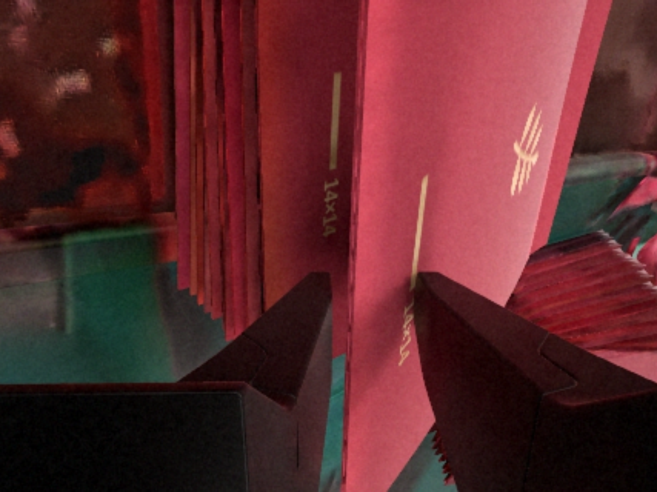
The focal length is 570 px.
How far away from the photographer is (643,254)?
1.449 feet

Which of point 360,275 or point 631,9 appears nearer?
point 360,275

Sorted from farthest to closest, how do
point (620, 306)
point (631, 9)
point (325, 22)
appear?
point (620, 306), point (631, 9), point (325, 22)

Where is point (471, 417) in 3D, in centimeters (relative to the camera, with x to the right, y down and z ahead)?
(2.0, 2.4, 8.1)

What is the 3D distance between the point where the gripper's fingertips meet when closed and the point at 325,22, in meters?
0.06

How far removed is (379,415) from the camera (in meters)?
0.12

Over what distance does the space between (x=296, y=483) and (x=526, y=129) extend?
0.380ft

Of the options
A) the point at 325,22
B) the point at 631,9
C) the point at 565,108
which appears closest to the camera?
the point at 325,22

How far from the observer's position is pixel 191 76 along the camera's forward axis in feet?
0.53

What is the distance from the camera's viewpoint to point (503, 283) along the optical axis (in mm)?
191

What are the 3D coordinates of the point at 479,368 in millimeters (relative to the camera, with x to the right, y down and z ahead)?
(20, 17, 77)

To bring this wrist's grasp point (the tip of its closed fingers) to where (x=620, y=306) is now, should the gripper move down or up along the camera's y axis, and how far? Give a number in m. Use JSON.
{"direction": "down", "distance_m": 0.030}

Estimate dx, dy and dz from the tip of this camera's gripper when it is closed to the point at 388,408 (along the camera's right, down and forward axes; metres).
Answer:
(0.005, 0.025, 0.012)

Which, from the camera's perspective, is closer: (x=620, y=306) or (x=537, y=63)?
(x=537, y=63)

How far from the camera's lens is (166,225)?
19.7 cm

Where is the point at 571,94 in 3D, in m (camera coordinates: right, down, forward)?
(0.087, -0.054, 0.202)

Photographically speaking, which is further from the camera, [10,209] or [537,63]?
[10,209]

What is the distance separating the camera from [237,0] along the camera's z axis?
127 millimetres

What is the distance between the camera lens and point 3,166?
16.3 cm

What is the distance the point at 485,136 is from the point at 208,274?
4.30 inches

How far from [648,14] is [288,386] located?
0.35m

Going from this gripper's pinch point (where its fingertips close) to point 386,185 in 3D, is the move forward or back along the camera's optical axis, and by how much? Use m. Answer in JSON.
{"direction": "back", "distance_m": 0.028}

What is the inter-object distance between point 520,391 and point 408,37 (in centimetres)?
4.6

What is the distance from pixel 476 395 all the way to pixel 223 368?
0.04 meters

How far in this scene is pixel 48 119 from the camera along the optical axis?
163 millimetres

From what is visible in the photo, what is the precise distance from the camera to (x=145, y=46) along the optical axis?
0.549 ft

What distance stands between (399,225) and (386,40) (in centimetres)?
3.3
